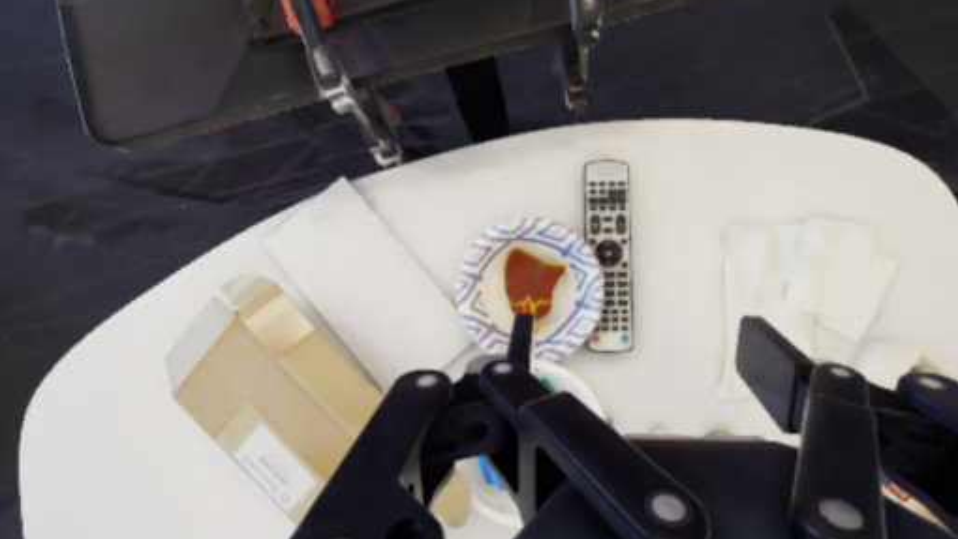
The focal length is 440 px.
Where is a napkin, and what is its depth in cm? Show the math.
Position in the image: (855, 284)
Edges: (818, 320), (859, 223)
Apparent size = √((859 − 818)² + (320 − 223)²) = 105 px
Physical size ≈ 11.8 cm
Distance from the camera = focal length × physical size / apparent size = 440 × 11.8 / 105 = 49.4 cm
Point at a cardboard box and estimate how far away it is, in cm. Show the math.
Position in the image: (237, 361)
Edges: (216, 444), (325, 338)
Apparent size = √((325 − 216)² + (444 − 338)²) = 152 px
Physical size ≈ 15.3 cm
Distance from the camera = focal length × physical size / apparent size = 440 × 15.3 / 152 = 44.3 cm
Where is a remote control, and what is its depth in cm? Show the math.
Position in the image: (607, 224)
Edges: (605, 159), (610, 352)
Apparent size = √((610 − 605)² + (352 − 159)²) = 193 px
Physical size ≈ 20.6 cm
Distance from the camera = focal length × physical size / apparent size = 440 × 20.6 / 193 = 47.0 cm
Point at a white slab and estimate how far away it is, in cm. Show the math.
Position in the image: (387, 290)
Edges: (329, 324), (411, 255)
Apparent size = √((411 − 329)² + (324 − 255)²) = 107 px
Physical size ≈ 11.5 cm
Distance from the camera = focal length × physical size / apparent size = 440 × 11.5 / 107 = 47.3 cm
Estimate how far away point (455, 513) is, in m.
0.399
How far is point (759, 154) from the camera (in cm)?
49.9
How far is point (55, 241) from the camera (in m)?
1.216
